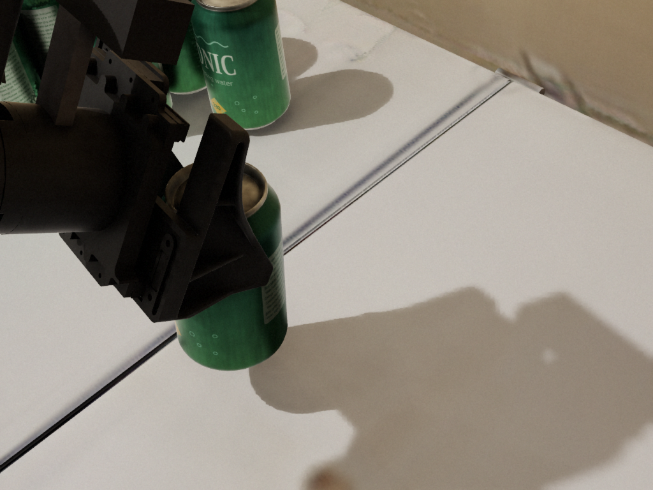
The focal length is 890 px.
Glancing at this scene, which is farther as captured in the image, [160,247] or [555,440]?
[555,440]

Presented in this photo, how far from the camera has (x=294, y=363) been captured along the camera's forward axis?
1.887ft

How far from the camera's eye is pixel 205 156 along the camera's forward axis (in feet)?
1.279

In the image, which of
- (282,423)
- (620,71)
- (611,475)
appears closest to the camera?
(611,475)

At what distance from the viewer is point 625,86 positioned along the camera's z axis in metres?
0.740

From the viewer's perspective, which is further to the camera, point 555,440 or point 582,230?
point 582,230

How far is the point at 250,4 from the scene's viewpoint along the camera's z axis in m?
0.654

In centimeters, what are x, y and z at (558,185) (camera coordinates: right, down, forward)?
(17.3, -4.4, 66.1)

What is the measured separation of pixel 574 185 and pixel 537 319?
130 mm

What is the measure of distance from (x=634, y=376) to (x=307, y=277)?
225 mm

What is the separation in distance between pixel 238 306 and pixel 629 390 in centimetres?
24.6

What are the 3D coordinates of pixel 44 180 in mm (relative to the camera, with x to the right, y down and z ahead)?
(-116, -26, 365)

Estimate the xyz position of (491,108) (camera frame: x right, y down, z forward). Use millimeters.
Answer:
(136, -112, 728)

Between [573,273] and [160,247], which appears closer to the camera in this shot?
[160,247]

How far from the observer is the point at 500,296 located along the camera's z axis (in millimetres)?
596

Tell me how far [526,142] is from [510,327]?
0.599 feet

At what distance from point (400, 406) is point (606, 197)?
9.13 inches

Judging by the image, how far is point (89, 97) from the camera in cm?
41.2

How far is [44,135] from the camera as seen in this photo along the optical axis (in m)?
0.367

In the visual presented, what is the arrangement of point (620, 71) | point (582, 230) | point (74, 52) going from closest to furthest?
point (74, 52) → point (582, 230) → point (620, 71)

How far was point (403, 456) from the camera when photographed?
52.3 centimetres

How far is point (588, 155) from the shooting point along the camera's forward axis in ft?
2.229

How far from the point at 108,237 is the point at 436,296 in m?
0.265
